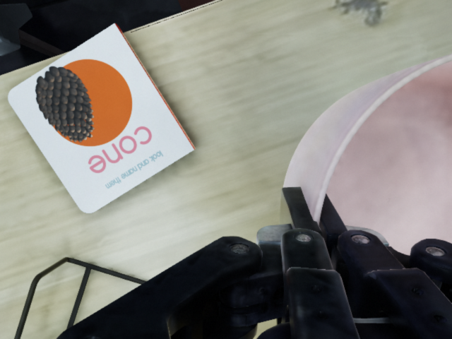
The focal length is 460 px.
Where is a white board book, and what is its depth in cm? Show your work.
Position in the image: (106, 155)
Edges: (59, 58), (139, 183)
Span in pixels = √((139 - 59)² + (183 - 58)²) = 148 px
Physical span ≈ 9.9 cm
Distance = focal length × physical span / span in pixels = 460 × 9.9 / 148 = 30.8 cm
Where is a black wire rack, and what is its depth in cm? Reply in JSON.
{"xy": [21, 325], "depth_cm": 28.6}
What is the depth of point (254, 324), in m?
0.13
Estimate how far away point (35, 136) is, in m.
0.31
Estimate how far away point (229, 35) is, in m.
0.32
